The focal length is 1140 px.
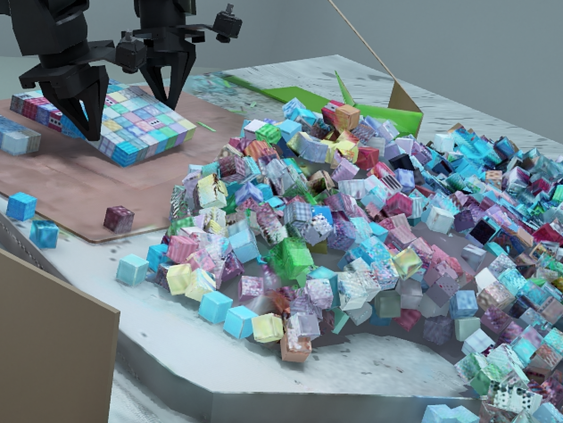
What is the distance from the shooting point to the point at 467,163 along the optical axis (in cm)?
145.1

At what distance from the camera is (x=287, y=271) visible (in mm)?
1049

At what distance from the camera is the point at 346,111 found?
1236 millimetres

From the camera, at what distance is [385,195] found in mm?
1183

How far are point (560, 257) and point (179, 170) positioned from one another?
44.7cm

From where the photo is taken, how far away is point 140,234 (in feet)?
3.748

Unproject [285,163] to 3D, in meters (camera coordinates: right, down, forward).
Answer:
(0.004, -0.050, 1.197)

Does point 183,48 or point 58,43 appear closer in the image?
point 58,43

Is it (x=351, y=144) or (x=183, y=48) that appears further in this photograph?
(x=183, y=48)

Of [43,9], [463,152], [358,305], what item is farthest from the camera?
[463,152]

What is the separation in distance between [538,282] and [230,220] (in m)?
0.308

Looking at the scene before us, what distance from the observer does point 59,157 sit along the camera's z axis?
127.9 cm

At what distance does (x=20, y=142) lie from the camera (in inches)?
49.11

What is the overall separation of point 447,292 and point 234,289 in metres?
0.195

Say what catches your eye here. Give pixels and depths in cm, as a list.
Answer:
- open cardboard box [404,112]: 150.9 cm

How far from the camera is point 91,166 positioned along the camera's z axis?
127.9 cm

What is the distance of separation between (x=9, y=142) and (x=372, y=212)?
40.7cm

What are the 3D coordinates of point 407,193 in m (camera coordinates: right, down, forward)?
(0.138, -0.020, 1.252)
